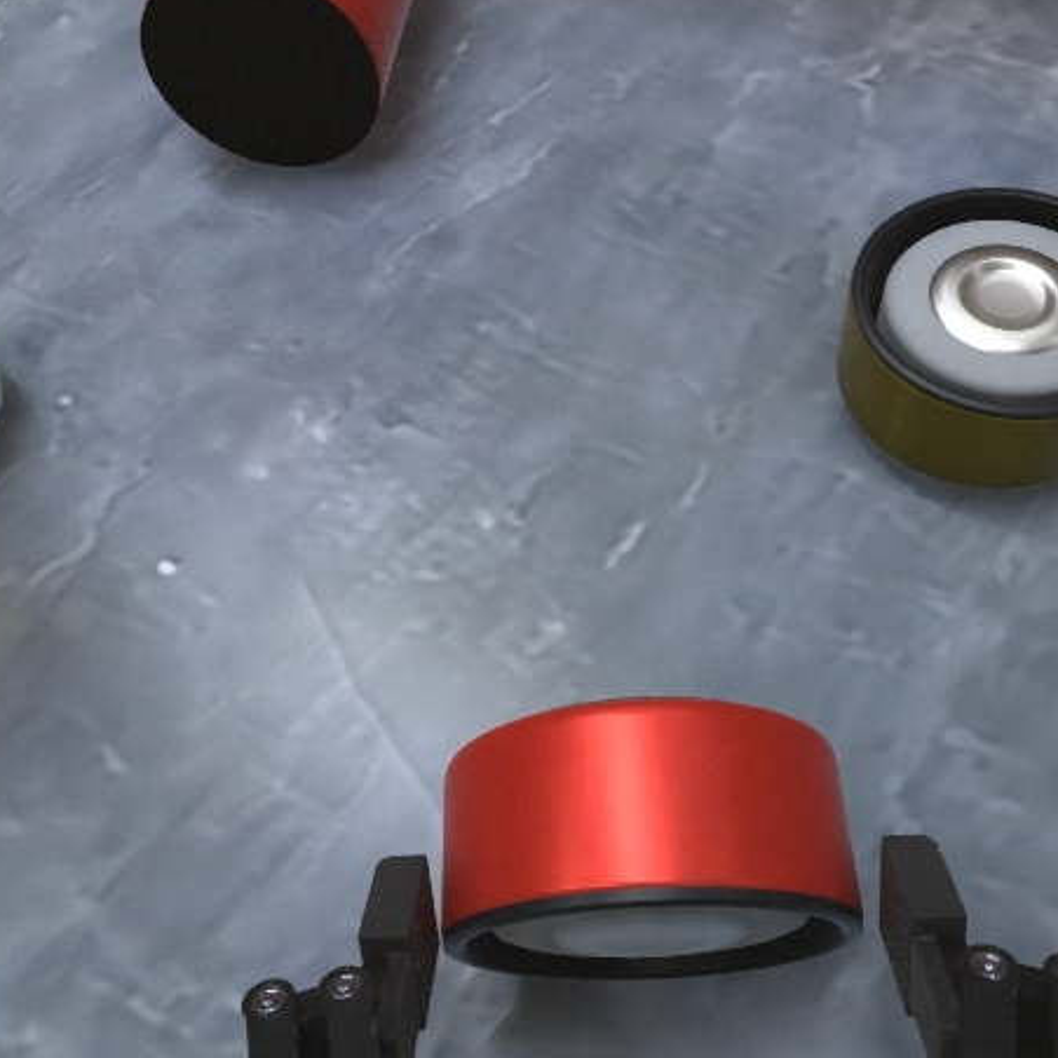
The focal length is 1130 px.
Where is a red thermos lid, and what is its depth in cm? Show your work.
Pixel: (594, 841)
Opposite edges: (443, 838), (850, 838)
Size in pixels = 850 − 443 = 407 px
Actual size ≈ 6.1 cm
Distance from the camera = focal length × actual size / size in pixels = 1130 × 6.1 / 407 = 16.9 cm
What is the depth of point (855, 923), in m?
0.165
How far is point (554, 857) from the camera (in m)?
0.156
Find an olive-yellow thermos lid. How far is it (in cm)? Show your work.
Pixel: (1054, 299)
Opposite edges: (965, 487), (1039, 192)
Size in pixels = √((1039 − 965)² + (487 − 192)²) = 304 px
Actual size ≈ 7.0 cm
Distance from the camera = focal length × actual size / size in pixels = 1130 × 7.0 / 304 = 26.0 cm
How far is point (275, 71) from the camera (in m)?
0.306
